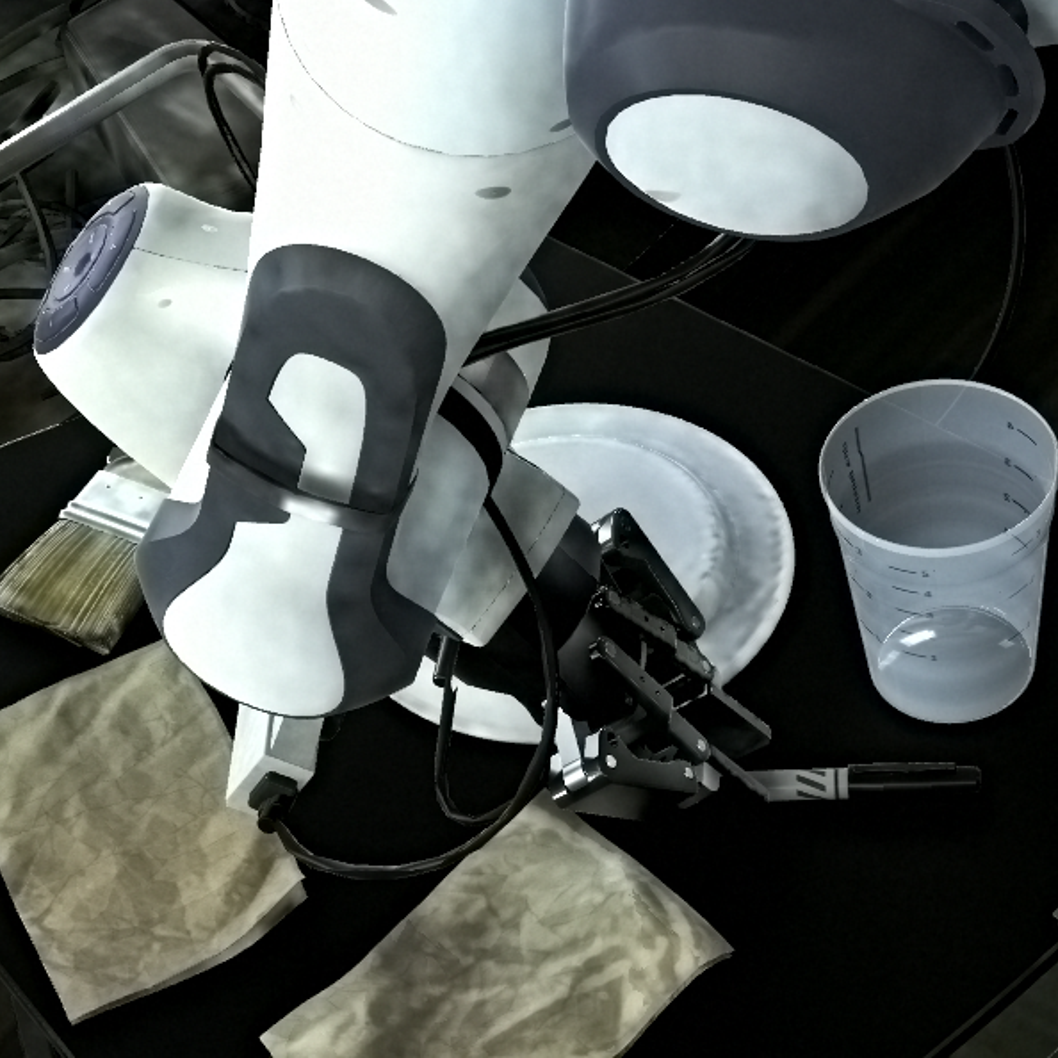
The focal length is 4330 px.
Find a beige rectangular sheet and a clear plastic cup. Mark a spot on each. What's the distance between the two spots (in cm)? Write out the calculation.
Beige rectangular sheet: at (61, 813), depth ≈ 171.3 cm
Clear plastic cup: at (957, 651), depth ≈ 167.1 cm
Offset in the image plane ≈ 35.8 cm
Depth offset = 171.3 - 167.1 = 4.2 cm
Distance = √(offset in the image plane² + depth offset²) = √(35.8² + 4.2²) = 36.0 cm
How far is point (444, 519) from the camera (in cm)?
142.0
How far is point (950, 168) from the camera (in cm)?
108.7
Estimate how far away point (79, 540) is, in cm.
180.6
